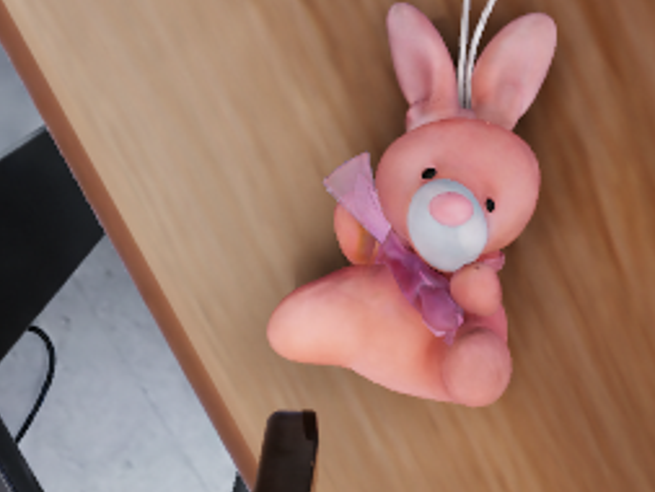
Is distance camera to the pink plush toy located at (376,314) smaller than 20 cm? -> No.
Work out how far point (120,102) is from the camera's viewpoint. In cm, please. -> 25.3
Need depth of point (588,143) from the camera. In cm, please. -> 25.2
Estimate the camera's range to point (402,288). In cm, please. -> 23.4
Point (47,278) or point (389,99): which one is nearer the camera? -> point (389,99)
